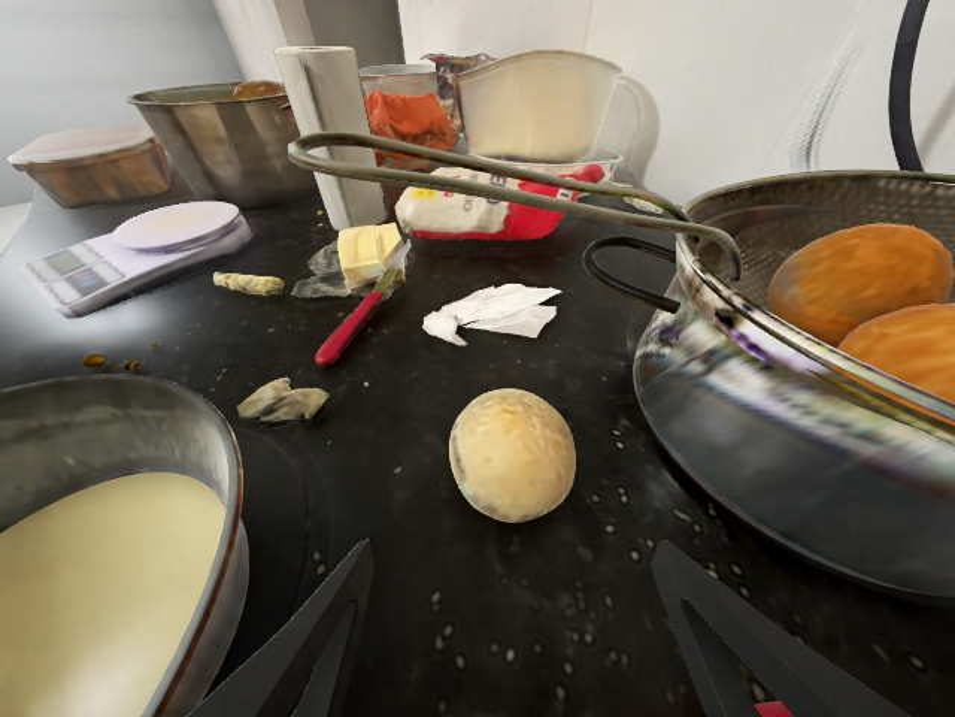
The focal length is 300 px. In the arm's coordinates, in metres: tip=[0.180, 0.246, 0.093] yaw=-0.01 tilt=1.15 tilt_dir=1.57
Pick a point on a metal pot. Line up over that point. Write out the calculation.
Metal pot: pixel (858, 516)
Spot straight below the gripper: (501, 585)
Gap right in the image ≈ 0.159 m
Gap up in the image ≈ 0.019 m
Image right, in the arm's axes = (cos(yaw), sin(yaw)) = (cos(-0.01), sin(-0.01)) = (1.000, -0.010)
Image up, in the arm's axes = (-sin(yaw), cos(yaw)) = (0.010, 1.000)
Move = gap right · image right + gap up · image up = 0.159 · (1.000, -0.010) + 0.019 · (0.010, 1.000) = (0.159, 0.017) m
Target = tip + move = (0.180, 0.246) + (0.159, 0.017) = (0.339, 0.263) m
Distance to move = √(0.159² + 0.017²) = 0.160 m
Lined up before moving (within 0.02 m)? 0.160 ≥ 0.02, so no
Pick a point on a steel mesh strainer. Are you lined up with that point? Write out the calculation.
Steel mesh strainer: pixel (757, 259)
Spot straight below the gripper: (501, 585)
Gap right in the image ≈ 0.214 m
Gap up in the image ≈ 0.205 m
Image right, in the arm's axes = (cos(yaw), sin(yaw)) = (cos(-0.01), sin(-0.01)) = (1.000, -0.010)
Image up, in the arm's axes = (-sin(yaw), cos(yaw)) = (0.010, 1.000)
Move = gap right · image right + gap up · image up = 0.214 · (1.000, -0.010) + 0.205 · (0.010, 1.000) = (0.216, 0.203) m
Target = tip + move = (0.180, 0.246) + (0.216, 0.203) = (0.396, 0.449) m
Distance to move = √(0.216² + 0.203²) = 0.296 m
Lined up (within 0.02 m)? 0.296 ≥ 0.02, so no
